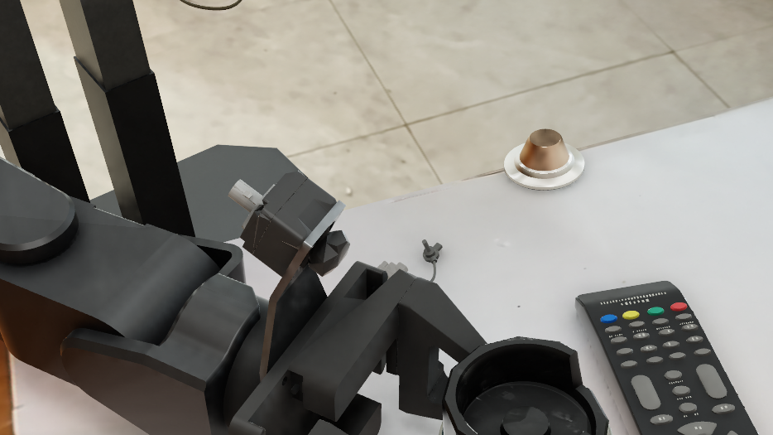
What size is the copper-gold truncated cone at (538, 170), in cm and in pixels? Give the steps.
Actual size ≈ 3.5 cm
Endpoints: (522, 187), (566, 143)
Apparent size = √((566 - 522)² + (187 - 143)²) = 62 px
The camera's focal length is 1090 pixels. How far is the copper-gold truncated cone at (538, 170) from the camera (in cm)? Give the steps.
Distance = focal length · actual size / apparent size = 1090 · 3.5 / 62 = 61.5 cm
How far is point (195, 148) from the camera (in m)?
1.959
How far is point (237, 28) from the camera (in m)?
2.243
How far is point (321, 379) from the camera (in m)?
0.412
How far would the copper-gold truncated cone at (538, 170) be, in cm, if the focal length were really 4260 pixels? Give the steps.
Distance = focal length · actual size / apparent size = 4260 · 3.5 / 62 = 240.5 cm
